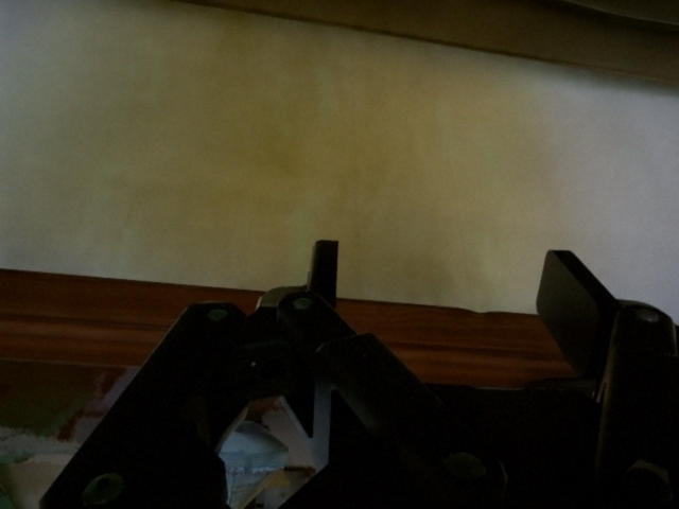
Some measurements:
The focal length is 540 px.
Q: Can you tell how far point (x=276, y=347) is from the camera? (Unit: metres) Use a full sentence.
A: The z-distance from the camera to point (x=276, y=347) is 0.117 metres.
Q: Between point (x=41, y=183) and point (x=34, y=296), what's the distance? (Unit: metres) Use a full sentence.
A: The direct distance between point (x=41, y=183) and point (x=34, y=296) works out to 0.153 metres.
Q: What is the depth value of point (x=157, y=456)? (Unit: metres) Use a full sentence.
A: The distance between the lens and point (x=157, y=456) is 0.078 metres.
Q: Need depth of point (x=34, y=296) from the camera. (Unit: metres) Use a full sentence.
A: Looking through the camera, point (x=34, y=296) is about 0.250 metres away.
